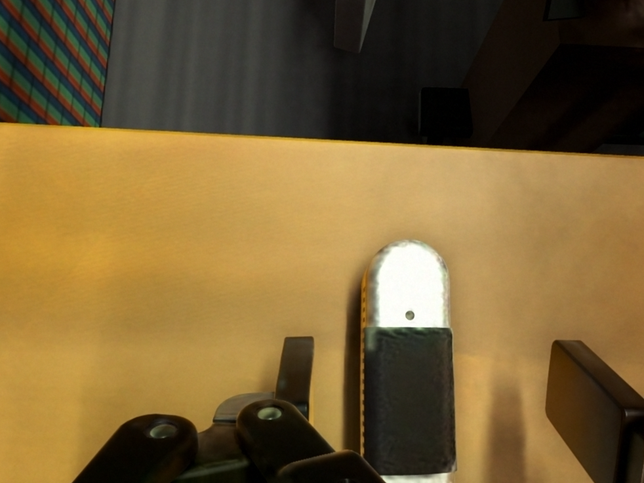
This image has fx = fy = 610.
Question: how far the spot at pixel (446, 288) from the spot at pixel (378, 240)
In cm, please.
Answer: 3.3 centimetres.

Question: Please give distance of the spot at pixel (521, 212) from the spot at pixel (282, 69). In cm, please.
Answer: 87.7 centimetres.

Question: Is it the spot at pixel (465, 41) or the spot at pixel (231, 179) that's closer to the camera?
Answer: The spot at pixel (231, 179).

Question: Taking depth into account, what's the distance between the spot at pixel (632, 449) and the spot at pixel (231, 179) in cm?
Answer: 13.3 centimetres.

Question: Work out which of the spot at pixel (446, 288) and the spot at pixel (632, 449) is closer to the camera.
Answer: The spot at pixel (632, 449).

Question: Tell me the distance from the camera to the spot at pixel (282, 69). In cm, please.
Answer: 101.8 centimetres.

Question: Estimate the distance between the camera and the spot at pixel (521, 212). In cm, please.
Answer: 19.5 centimetres.

